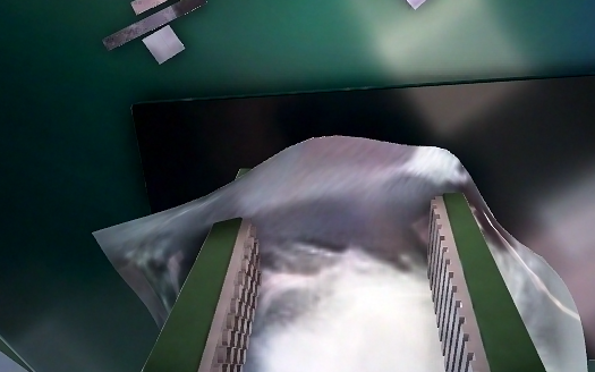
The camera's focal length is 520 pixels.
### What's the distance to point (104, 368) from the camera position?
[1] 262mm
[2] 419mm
[1] 262mm

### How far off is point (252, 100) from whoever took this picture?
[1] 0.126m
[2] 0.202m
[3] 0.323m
[2] 0.202m

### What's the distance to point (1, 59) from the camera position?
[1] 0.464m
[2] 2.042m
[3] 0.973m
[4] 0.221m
[4] 0.221m

